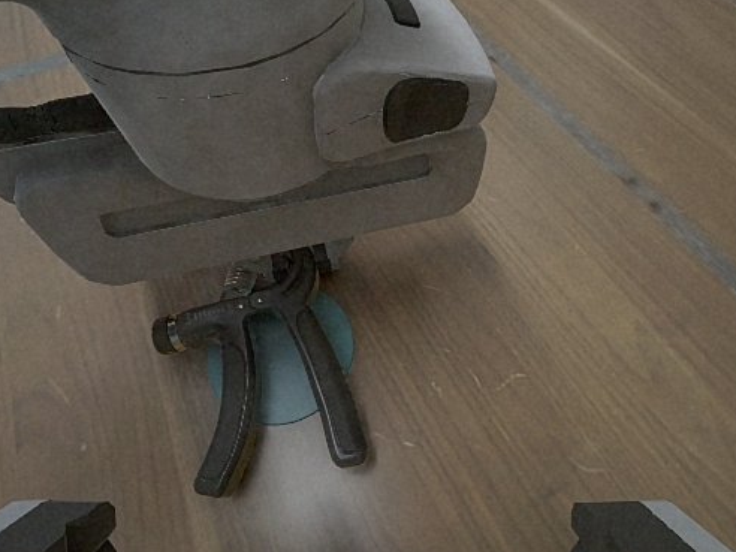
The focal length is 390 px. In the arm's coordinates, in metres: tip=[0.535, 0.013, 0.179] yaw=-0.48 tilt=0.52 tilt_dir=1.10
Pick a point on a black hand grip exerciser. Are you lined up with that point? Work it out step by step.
Black hand grip exerciser: at (235, 446)
Going straight down, the gripper lands at: (366, 498)
Gap right in the image ≈ -0.063 m
Gap up in the image ≈ 0.024 m
Image right, in the arm's axes = (cos(yaw), sin(yaw)) = (cos(-0.48), sin(-0.48)) = (0.887, -0.462)
Image up, in the arm's axes = (-sin(yaw), cos(yaw)) = (0.462, 0.887)
Move = gap right · image right + gap up · image up = -0.063 · (0.887, -0.462) + 0.024 · (0.462, 0.887) = (-0.045, 0.050) m
Goal = tip + move = (0.535, 0.013) + (-0.045, 0.050) = (0.490, 0.063) m
Distance to move = √((-0.045)² + 0.050²) = 0.067 m
Lined up (within 0.02 m)? 0.067 ≥ 0.02, so no
